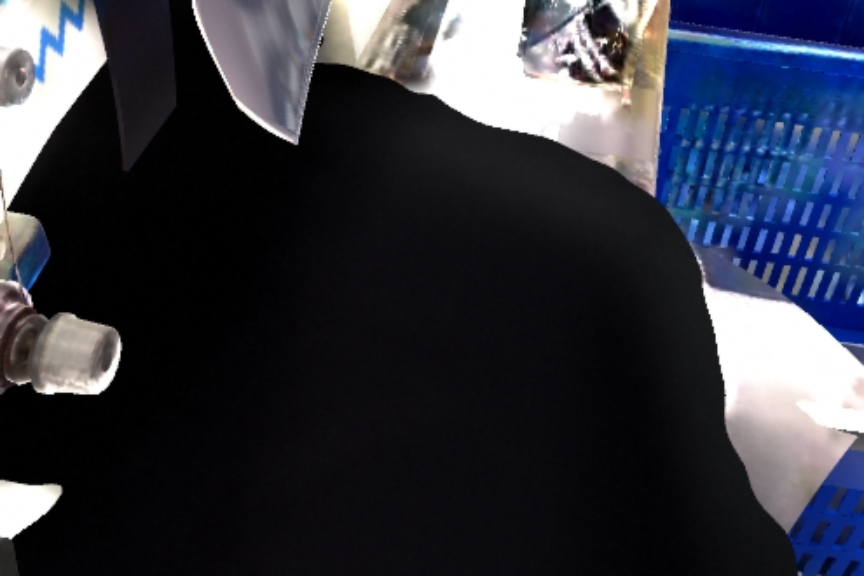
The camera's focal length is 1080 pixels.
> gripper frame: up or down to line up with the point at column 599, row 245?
Down
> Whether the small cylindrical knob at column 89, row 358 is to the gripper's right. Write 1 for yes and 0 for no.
0
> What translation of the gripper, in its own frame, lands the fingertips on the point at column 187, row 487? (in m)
Left by 0.103 m, down by 0.153 m and forward by 0.203 m
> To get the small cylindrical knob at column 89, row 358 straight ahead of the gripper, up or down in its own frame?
Down
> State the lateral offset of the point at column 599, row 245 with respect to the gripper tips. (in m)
Right by 0.037 m
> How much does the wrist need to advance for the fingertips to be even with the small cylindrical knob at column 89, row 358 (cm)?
About 14.3 cm
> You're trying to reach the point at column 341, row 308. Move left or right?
Left
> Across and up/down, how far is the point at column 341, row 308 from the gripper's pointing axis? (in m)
Left by 0.056 m and down by 0.112 m
